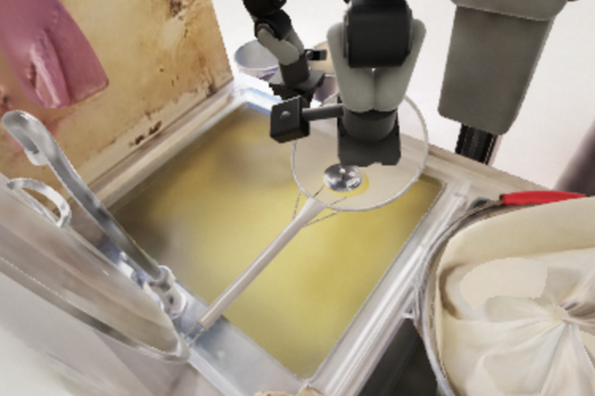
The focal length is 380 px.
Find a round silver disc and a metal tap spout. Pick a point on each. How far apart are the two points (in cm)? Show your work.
Round silver disc: pixel (333, 178), depth ≈ 72.9 cm
Metal tap spout: pixel (34, 134), depth ≈ 37.3 cm
Offset across the image ≈ 31.8 cm
Depth offset = 72.9 - 37.3 = 35.6 cm
Straight-line distance = sqrt(offset across the image^2 + depth offset^2) = sqrt(31.8^2 + 35.6^2) = 47.7 cm
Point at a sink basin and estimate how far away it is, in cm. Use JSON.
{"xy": [258, 347], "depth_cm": 52.6}
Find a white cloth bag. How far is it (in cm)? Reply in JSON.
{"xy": [576, 372], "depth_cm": 36.2}
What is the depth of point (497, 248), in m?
0.407
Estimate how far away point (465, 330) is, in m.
0.425
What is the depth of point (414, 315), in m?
0.380
